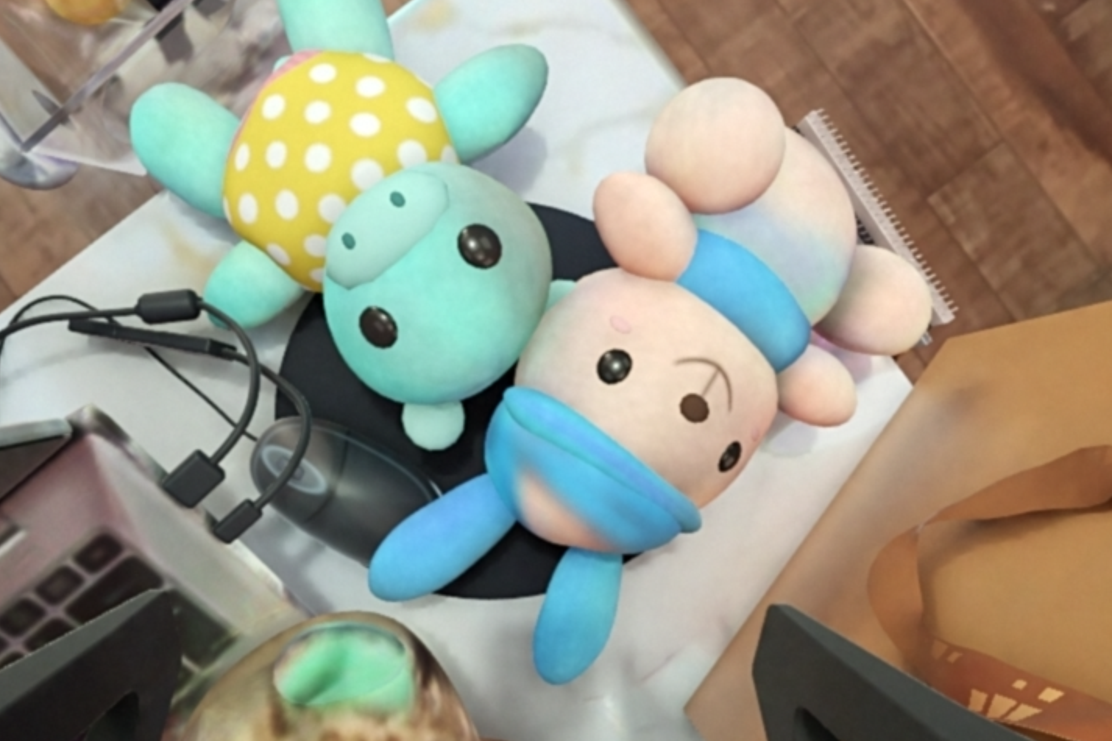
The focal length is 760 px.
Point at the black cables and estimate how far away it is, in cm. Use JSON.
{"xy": [198, 473], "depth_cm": 25.3}
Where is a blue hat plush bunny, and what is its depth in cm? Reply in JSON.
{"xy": [766, 251], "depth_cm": 26.6}
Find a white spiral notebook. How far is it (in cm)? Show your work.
Position in the image: (813, 122)
Edge pixels: (808, 115), (948, 321)
Span in the image = √((948 - 808)² + (321 - 115)²) = 249 px
Real span ≈ 27.4 cm
Depth = focal length × real span / span in the image = 760 × 27.4 / 249 = 83.6 cm
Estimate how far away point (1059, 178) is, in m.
1.098
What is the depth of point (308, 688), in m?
0.230
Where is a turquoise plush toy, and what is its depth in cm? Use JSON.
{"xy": [311, 172], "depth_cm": 28.3}
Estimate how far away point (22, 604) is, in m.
0.257
